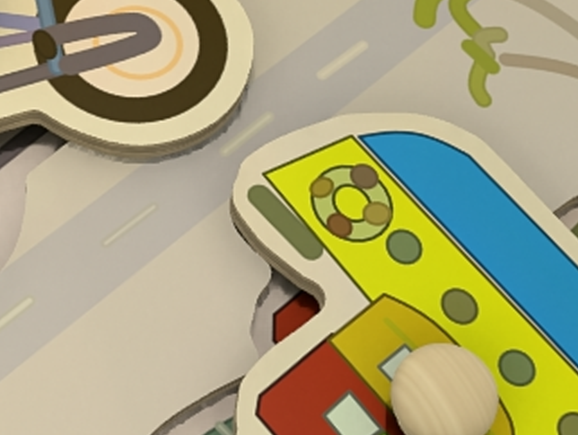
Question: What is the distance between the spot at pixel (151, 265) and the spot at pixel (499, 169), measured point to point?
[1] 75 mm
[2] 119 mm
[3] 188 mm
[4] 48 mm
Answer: [4]

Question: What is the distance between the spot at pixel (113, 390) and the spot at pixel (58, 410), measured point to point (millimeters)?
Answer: 7 mm

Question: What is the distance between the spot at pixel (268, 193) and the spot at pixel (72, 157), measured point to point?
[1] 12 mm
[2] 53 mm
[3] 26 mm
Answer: [3]

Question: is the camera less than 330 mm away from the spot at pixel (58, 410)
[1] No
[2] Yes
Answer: [2]

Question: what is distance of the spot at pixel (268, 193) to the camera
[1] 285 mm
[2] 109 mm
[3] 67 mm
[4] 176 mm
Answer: [4]

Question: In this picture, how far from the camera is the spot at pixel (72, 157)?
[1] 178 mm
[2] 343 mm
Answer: [1]

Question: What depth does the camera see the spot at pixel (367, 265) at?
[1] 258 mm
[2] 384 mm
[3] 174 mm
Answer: [3]

